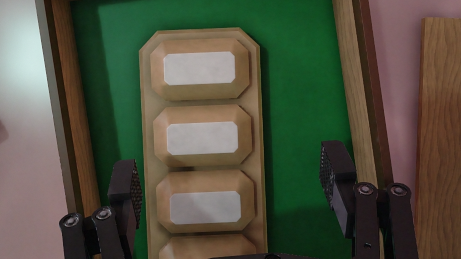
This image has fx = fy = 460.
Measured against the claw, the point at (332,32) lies right.
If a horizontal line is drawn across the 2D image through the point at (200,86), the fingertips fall below it.
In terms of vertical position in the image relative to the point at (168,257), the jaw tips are further up.
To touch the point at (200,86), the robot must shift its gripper 1 cm left, 2 cm up and 4 cm forward.
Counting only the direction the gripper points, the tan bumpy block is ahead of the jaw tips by 3 cm.
